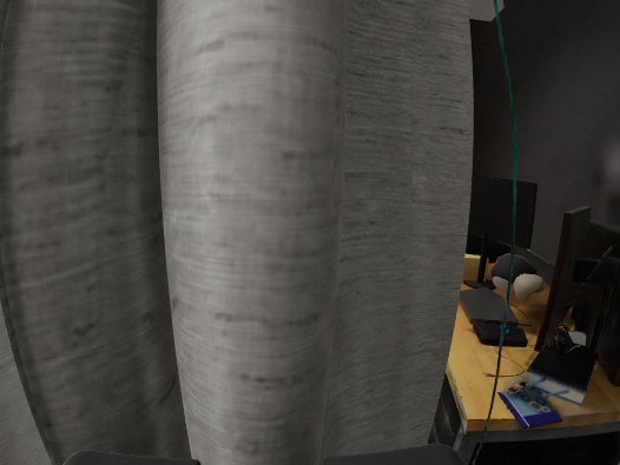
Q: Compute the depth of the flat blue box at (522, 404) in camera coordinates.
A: 893 millimeters
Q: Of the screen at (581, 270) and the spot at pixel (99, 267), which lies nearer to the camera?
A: the spot at pixel (99, 267)
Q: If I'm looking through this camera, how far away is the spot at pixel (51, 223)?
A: 58 millimeters
